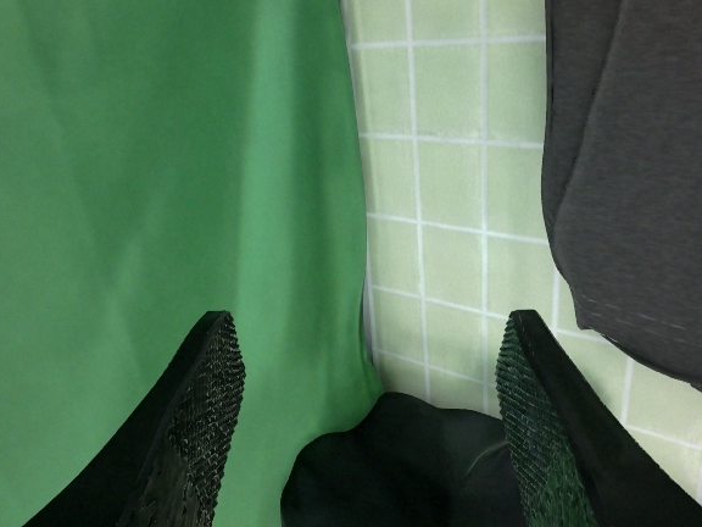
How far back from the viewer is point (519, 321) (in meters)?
0.122

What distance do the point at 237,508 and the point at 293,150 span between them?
7.95 inches

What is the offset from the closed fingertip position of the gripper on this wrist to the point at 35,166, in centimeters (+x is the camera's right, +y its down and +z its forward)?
(-12.1, -5.3, 9.3)

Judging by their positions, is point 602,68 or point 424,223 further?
point 424,223

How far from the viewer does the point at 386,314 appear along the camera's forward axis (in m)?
0.371

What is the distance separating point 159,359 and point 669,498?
235 mm

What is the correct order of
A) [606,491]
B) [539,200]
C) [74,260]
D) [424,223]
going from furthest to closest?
[424,223], [539,200], [74,260], [606,491]

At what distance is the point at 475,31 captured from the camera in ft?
0.886

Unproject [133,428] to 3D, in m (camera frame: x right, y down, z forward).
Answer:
(-0.036, 0.028, 0.101)

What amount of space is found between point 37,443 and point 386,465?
0.187 metres

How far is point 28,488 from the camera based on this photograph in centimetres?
24.4

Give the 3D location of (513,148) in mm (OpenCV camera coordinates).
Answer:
(78, -55, 279)

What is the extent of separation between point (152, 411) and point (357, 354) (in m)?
0.276

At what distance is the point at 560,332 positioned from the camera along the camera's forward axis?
0.982 ft

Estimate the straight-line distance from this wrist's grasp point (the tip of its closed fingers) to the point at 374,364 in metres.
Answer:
0.267

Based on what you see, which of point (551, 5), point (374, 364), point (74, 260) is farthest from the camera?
point (374, 364)

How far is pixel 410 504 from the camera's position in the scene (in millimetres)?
331

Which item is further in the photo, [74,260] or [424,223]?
[424,223]

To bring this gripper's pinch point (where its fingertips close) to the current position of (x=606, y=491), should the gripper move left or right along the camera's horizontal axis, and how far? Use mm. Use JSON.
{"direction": "right", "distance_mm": 33}

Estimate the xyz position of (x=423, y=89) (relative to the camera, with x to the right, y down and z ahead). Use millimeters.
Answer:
(37, -88, 298)

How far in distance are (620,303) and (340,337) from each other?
167mm

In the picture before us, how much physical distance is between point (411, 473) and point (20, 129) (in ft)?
0.849

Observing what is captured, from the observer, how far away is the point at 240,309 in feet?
0.999

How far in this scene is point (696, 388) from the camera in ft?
0.856

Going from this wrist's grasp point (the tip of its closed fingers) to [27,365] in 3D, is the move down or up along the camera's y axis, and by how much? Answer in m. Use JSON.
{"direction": "down", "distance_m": 0.023}

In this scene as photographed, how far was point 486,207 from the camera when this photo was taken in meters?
0.300

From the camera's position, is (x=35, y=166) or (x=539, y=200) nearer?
(x=35, y=166)
